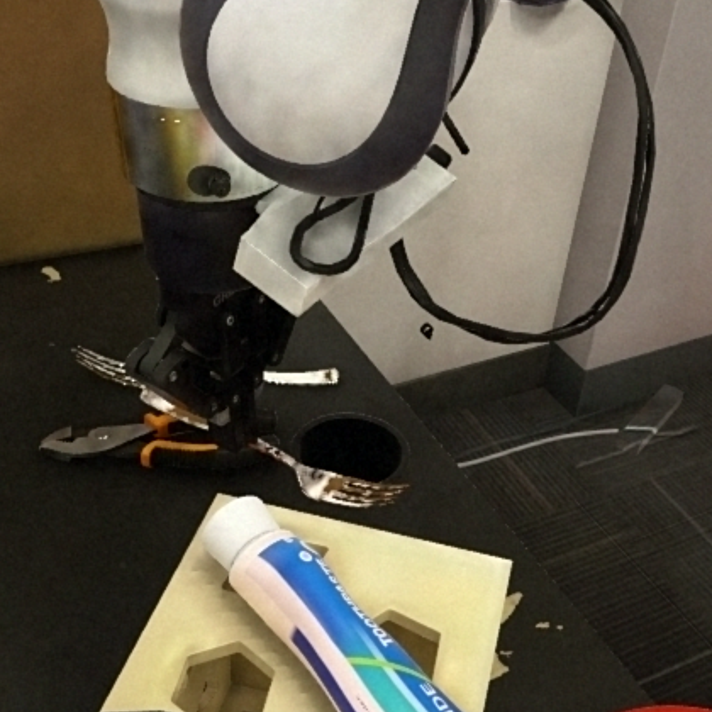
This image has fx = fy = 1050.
Can you tell me whether point (361,370) or point (628,456) is closer to the camera? point (361,370)
depth of point (675,689) 1.479 meters
Find how much deeper point (680,502) is than the fork at (328,489) in this image. 1.185 meters
